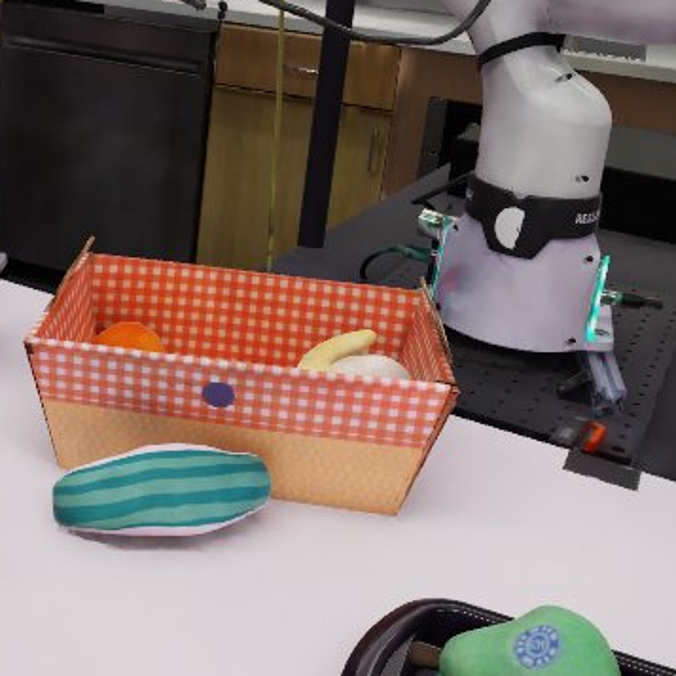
* **width of the watermelon slice toy at pixel x=199, y=478:** 2.0in
* **max dimension of the watermelon slice toy at pixel x=199, y=478:** 5.1in
